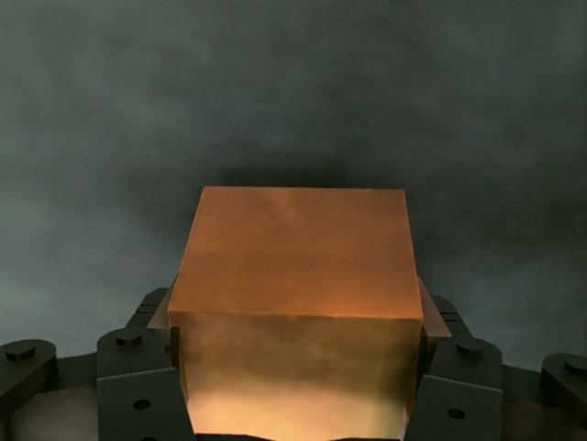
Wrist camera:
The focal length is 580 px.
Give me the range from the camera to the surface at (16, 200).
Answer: 17.9cm
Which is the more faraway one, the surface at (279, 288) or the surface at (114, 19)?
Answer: The surface at (114, 19)
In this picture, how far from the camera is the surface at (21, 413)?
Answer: 10.3cm
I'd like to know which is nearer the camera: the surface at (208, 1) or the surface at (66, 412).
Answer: The surface at (66, 412)
